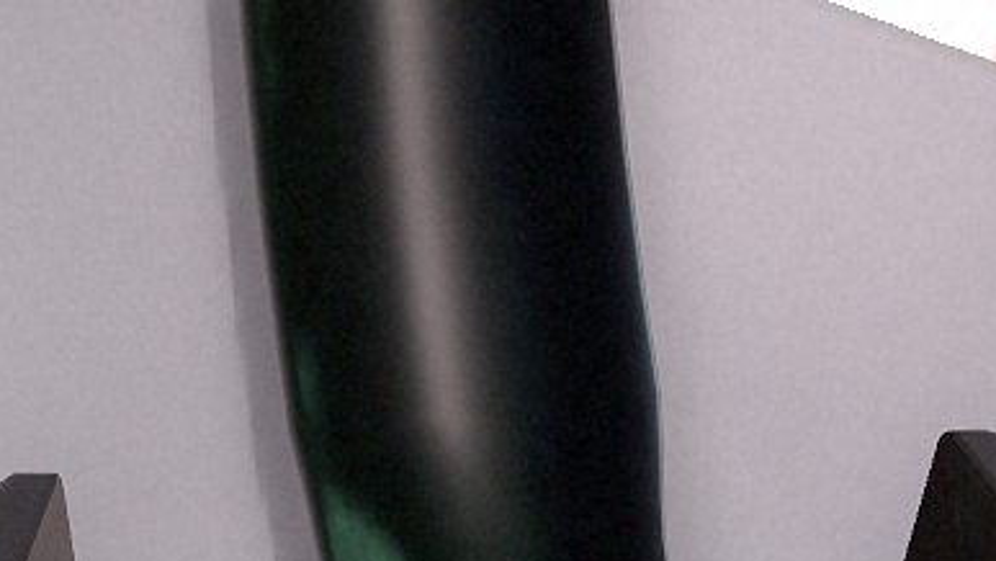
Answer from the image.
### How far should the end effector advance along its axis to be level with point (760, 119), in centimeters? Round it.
~5 centimeters.

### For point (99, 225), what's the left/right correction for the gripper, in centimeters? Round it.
3 centimeters to the left.

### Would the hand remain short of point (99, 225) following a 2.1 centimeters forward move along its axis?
Yes.

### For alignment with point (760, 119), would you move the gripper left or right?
Right.

